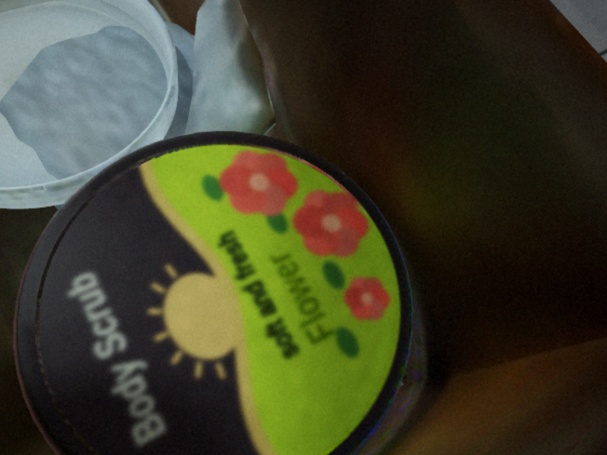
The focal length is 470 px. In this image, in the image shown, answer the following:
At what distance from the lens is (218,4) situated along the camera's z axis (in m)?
0.134

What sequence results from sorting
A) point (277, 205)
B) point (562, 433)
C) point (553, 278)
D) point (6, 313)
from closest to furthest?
point (562, 433)
point (553, 278)
point (277, 205)
point (6, 313)

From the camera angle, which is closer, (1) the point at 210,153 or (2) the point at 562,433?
(2) the point at 562,433

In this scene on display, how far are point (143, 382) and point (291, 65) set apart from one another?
0.316 feet

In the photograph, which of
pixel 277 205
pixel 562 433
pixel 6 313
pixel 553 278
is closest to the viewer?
pixel 562 433

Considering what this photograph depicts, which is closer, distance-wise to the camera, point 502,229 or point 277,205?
point 502,229

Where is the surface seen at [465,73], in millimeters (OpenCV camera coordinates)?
(30, -29, 86)

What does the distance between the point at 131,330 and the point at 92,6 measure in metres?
0.141

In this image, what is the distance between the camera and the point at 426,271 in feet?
0.429

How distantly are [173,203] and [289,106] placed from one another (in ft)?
0.202

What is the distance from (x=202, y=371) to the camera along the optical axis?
10.0 cm

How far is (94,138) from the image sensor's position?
0.538 feet

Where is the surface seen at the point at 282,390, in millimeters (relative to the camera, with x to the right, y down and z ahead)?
(-4, 35, 101)

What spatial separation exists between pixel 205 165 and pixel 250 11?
0.198 ft

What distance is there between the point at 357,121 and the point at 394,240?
3.4cm

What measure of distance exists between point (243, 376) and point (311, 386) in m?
0.015

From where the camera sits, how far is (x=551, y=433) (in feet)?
0.204

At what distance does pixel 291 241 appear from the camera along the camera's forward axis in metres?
0.114

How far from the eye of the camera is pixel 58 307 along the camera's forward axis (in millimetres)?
101

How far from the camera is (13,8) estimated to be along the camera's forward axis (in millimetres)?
182

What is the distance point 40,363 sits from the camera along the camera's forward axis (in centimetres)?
9.6

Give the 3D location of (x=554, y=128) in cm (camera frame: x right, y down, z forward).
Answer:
(4.1, -1.6, 7.5)
